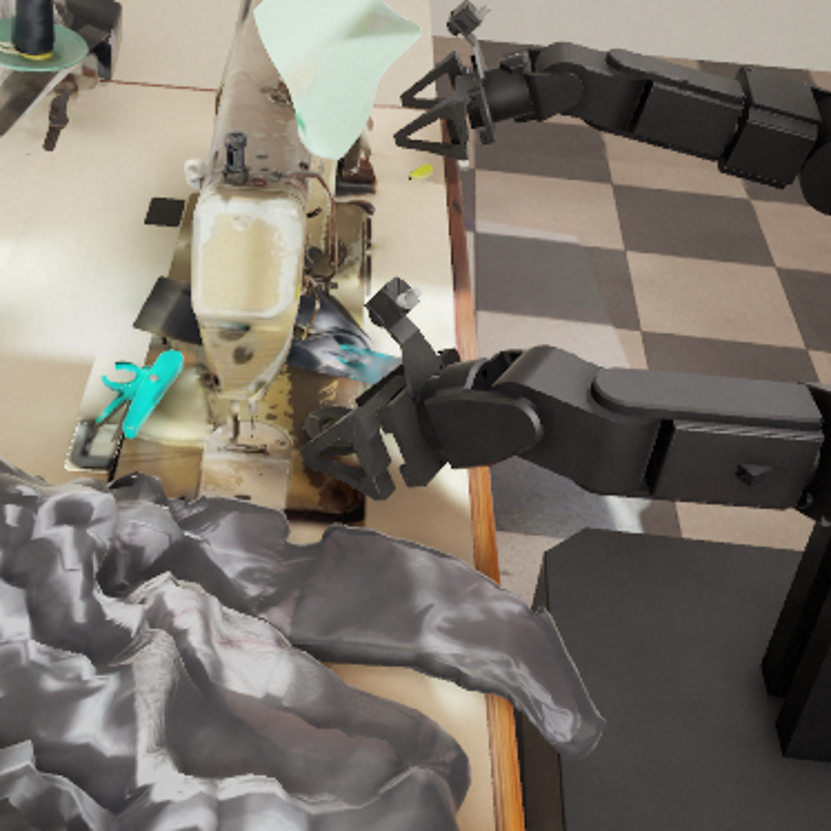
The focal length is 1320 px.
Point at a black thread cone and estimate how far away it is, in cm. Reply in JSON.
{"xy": [27, 32], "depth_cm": 133.8}
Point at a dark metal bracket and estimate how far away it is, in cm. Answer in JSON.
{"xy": [9, 101], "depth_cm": 131.5}
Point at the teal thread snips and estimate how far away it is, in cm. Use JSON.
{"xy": [143, 403], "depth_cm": 101.9}
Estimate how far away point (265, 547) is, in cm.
89.6
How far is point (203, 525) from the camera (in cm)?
89.6
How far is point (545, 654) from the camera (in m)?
0.861
